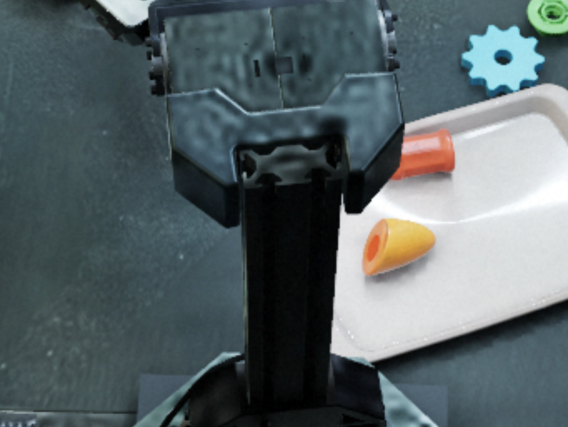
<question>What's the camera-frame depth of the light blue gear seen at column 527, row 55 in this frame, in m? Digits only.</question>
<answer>1.45</answer>
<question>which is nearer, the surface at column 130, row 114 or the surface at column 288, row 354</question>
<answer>surface at column 288, row 354</answer>
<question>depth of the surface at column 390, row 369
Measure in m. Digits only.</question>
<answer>1.35</answer>
